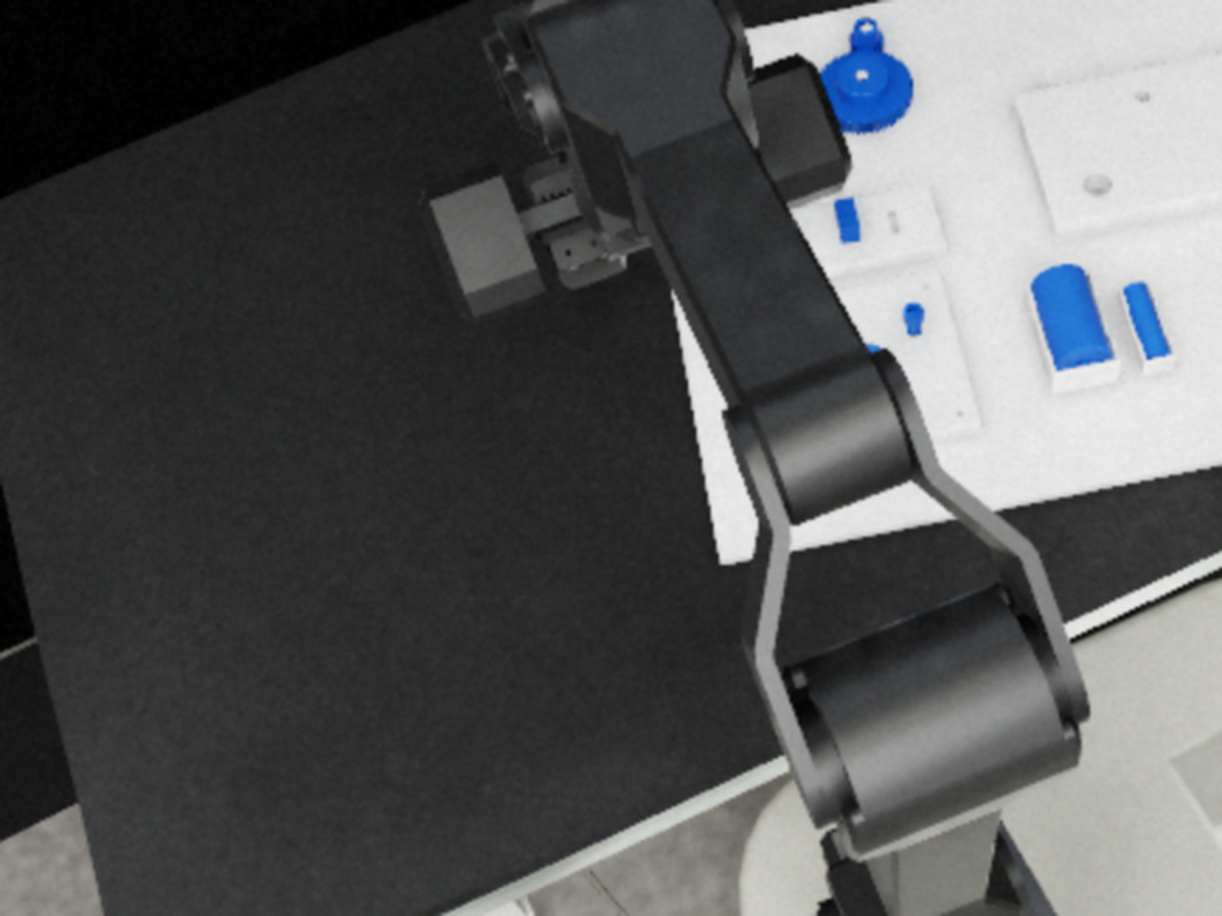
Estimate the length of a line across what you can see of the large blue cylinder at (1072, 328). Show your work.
Physical span ≈ 6.1 cm
Edge pixels: (1052, 267), (1085, 365)
Span in the image = √((1085 − 1052)² + (365 − 267)²) = 103 px
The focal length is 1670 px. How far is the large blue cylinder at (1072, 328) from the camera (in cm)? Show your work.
Depth = focal length × physical span / span in the image = 1670 × 6.1 / 103 = 98.9 cm
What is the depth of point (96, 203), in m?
1.114
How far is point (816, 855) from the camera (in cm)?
141.3
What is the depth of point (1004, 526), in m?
0.454
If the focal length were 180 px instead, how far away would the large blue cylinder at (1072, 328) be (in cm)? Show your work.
Depth = focal length × physical span / span in the image = 180 × 6.1 / 103 = 10.7 cm
